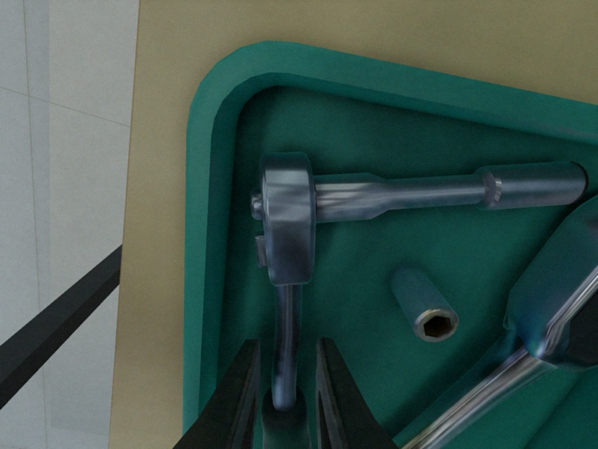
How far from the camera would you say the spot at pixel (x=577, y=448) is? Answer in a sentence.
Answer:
The spot at pixel (x=577, y=448) appears at a camera distance of 11.6 cm.
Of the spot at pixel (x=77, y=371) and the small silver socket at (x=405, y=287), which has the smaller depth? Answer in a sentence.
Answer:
Of the small silver socket at (x=405, y=287) and the spot at pixel (x=77, y=371), the one nearer the lens is the small silver socket at (x=405, y=287).
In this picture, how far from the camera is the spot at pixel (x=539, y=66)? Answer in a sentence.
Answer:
The spot at pixel (x=539, y=66) lies at roughly 7.5 cm from the camera.
